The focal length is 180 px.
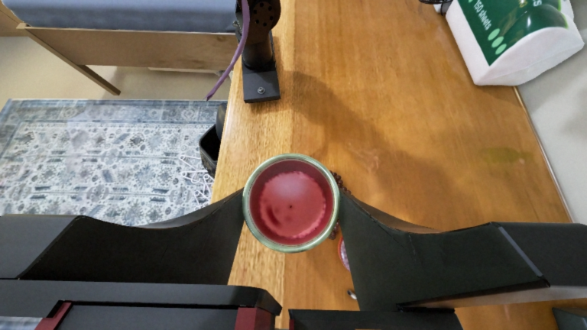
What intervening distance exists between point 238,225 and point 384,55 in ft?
1.576

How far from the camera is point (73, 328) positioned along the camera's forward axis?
0.082ft

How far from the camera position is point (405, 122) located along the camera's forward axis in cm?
35.2

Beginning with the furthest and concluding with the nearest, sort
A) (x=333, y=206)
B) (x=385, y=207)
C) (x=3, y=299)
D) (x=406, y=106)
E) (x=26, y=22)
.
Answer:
1. (x=26, y=22)
2. (x=406, y=106)
3. (x=385, y=207)
4. (x=333, y=206)
5. (x=3, y=299)

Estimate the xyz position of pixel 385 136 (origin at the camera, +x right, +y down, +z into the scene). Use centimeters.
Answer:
(18.1, -5.6, 34.4)

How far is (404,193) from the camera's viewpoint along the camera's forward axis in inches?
12.17

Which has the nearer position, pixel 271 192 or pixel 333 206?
pixel 333 206

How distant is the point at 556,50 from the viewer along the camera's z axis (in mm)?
298

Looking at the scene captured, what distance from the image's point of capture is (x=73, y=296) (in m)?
0.026

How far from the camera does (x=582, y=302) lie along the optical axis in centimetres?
25.6

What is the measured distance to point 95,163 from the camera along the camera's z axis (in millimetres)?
1313

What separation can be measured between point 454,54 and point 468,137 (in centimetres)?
21.4

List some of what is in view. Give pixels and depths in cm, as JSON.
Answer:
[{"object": "red candle jar", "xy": [307, 213], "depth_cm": 18.6}]

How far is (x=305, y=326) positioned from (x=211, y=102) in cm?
166.1

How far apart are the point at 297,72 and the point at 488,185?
42.5cm

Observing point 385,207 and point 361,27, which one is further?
point 361,27

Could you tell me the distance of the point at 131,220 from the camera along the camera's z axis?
1.182m

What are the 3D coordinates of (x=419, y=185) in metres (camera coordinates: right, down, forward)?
(0.226, 0.036, 0.313)
